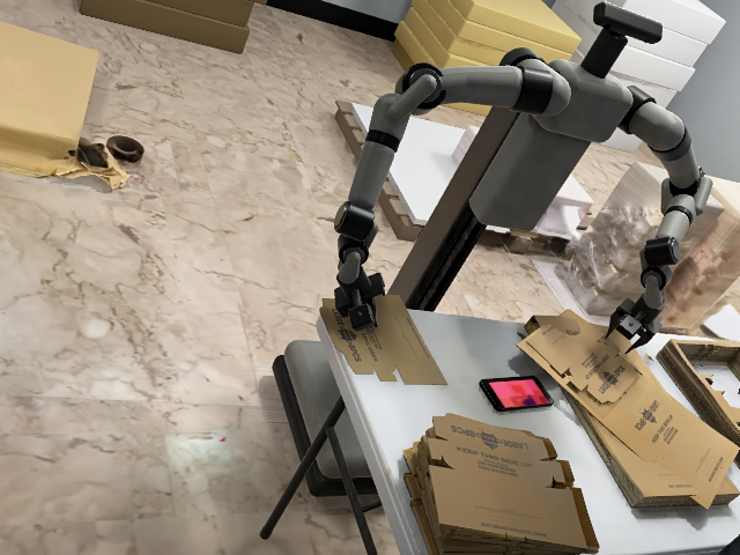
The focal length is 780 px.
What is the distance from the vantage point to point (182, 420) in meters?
2.203

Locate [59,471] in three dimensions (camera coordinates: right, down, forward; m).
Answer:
(-0.764, 0.477, 1.931)

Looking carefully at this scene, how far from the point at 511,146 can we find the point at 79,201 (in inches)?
64.83

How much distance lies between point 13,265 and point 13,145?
0.528m

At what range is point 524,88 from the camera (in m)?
1.497

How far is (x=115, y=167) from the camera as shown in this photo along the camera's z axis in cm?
293.3

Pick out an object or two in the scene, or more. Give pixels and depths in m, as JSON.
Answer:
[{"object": "printed cardboard sheet", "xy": [650, 485], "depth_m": 1.539}, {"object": "yellow wrapped block", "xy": [44, 102], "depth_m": 2.932}]

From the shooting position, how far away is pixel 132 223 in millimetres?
2765

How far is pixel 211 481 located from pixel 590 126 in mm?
1311

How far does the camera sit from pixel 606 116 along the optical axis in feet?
5.552

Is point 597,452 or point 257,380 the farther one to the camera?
point 257,380

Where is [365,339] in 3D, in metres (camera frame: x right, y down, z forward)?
(-0.008, 0.125, 1.580)

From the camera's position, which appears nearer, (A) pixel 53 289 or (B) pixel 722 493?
(B) pixel 722 493

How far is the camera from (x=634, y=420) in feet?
5.549

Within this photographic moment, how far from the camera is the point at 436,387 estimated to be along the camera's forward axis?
1559 mm

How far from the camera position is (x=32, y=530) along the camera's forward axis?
5.881 ft

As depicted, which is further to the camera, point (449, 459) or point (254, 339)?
point (254, 339)

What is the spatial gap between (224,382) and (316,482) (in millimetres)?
465
